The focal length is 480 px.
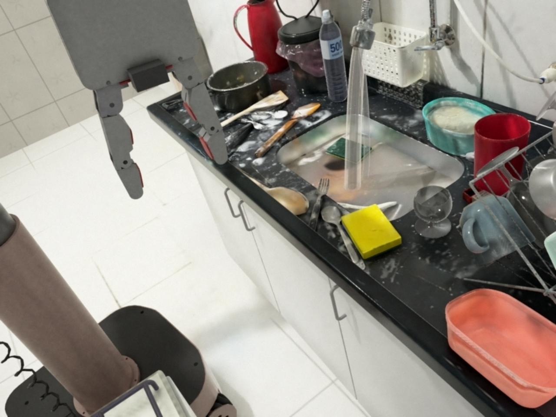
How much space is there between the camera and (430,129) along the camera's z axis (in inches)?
41.10

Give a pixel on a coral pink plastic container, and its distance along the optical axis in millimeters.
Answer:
(510, 363), 644 millimeters

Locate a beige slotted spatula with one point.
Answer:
(275, 97)

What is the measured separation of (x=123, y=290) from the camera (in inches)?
80.18

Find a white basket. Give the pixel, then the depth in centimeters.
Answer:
(412,60), 110.4 centimeters

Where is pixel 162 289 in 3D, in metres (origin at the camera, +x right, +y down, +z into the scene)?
(-0.477, 0.334, 1.991)

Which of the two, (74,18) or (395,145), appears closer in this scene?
(74,18)

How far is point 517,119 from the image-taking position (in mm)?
863

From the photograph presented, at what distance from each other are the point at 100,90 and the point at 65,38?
0.219 ft

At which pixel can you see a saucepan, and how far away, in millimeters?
[236, 91], 1351 millimeters

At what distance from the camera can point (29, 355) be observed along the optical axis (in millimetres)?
1877

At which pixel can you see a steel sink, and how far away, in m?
[441,159], 1.070 m

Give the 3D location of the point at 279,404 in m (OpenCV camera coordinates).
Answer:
(0.003, 0.606, 1.495)

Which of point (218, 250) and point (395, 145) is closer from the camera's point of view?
point (395, 145)

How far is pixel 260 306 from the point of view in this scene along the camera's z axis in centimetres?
180.7

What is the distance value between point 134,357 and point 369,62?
1064 mm

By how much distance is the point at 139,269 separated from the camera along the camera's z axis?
83.39 inches

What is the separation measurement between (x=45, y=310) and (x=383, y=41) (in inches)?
40.60

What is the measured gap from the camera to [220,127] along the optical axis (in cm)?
65.9

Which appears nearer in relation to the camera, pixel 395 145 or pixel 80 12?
pixel 80 12

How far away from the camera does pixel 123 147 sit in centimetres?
60.9

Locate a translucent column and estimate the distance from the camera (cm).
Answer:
[358, 69], 94.5 cm

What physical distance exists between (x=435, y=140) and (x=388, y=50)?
9.45 inches
